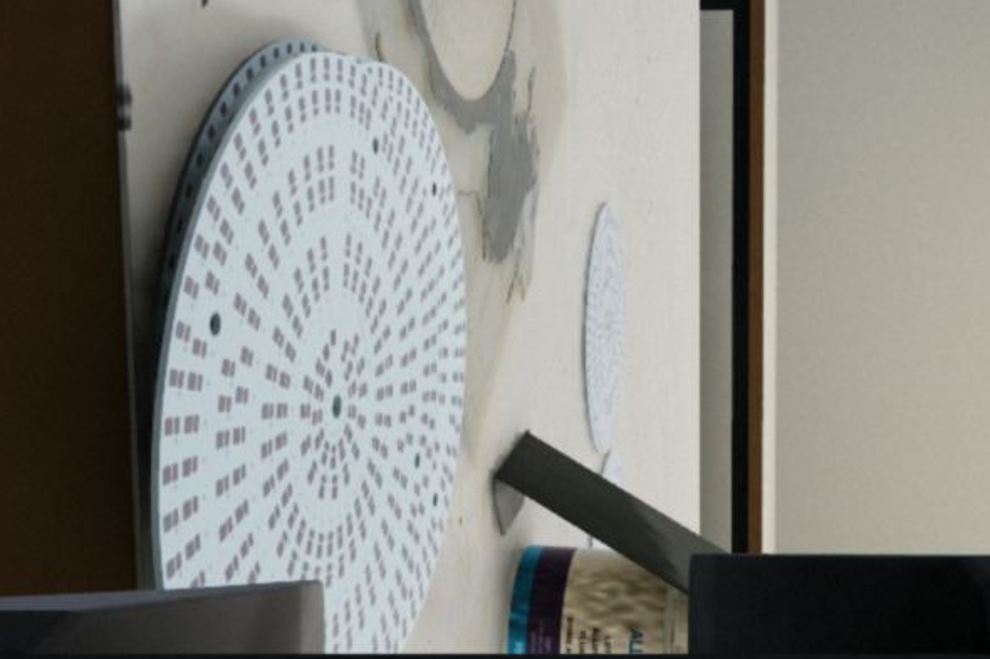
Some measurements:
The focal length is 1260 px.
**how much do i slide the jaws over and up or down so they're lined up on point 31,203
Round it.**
Left: 0.08 m; up: 0.04 m

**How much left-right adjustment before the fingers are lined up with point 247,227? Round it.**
Left: 0.04 m

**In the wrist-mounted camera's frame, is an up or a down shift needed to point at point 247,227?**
Up

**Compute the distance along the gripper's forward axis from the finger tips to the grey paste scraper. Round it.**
Around 0.28 m

